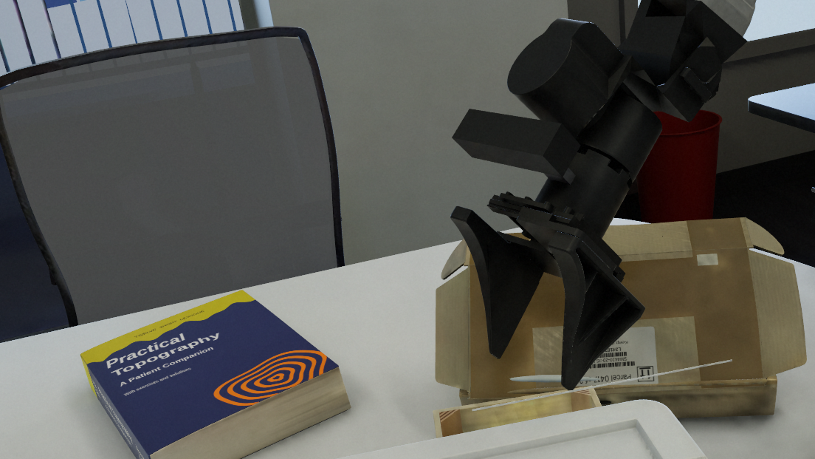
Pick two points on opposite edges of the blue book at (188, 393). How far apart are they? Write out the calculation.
Actual size: about 18.9 cm
Endpoints: (115, 426), (306, 340)
Apparent size = sqrt((306 - 115)^2 + (426 - 340)^2) = 209 px
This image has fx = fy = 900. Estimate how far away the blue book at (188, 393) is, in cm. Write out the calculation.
Distance from the camera = focal length * actual size / apparent size = 900 * 18.9 / 209 = 81.4 cm
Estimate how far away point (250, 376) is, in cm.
83.1
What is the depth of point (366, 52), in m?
2.315
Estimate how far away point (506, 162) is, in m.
0.619
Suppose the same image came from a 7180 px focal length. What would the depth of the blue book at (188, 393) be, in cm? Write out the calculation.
Distance from the camera = focal length * actual size / apparent size = 7180 * 18.9 / 209 = 649.3 cm
